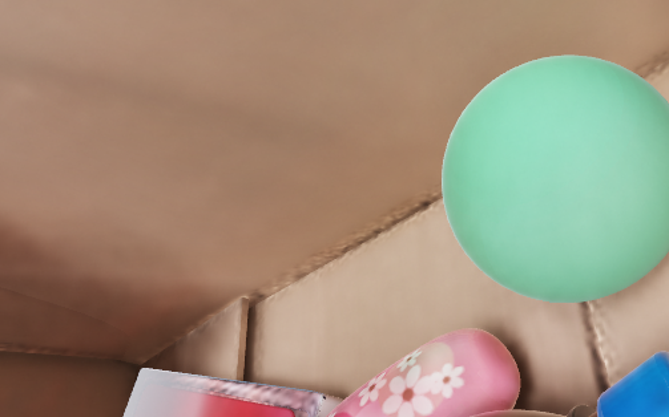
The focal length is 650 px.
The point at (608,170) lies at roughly 128 millimeters from the camera.
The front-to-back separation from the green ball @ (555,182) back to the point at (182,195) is 107 millimeters.
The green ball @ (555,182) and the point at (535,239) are 14 millimeters apart.
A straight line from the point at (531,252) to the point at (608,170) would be 25 millimeters long.
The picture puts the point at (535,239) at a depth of 135 millimeters.
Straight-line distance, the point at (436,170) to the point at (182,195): 88 millimeters.
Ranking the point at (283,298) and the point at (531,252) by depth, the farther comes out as the point at (283,298).
